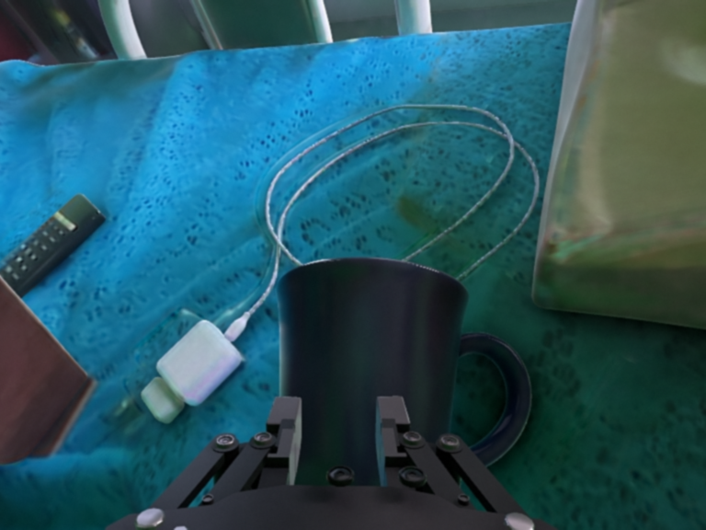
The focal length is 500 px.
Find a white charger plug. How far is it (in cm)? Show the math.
Pixel: (199, 352)
Edges: (150, 410), (225, 338)
Apparent size = √((225 - 150)² + (410 - 338)²) = 104 px
True size ≈ 6.0 cm
Depth = focal length · true size / apparent size = 500 · 6.0 / 104 = 28.8 cm
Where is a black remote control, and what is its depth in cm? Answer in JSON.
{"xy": [74, 220], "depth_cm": 42.1}
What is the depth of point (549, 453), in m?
0.242
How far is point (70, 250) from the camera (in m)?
0.419
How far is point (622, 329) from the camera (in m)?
0.264
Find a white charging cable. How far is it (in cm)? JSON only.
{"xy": [238, 329], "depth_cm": 31.9}
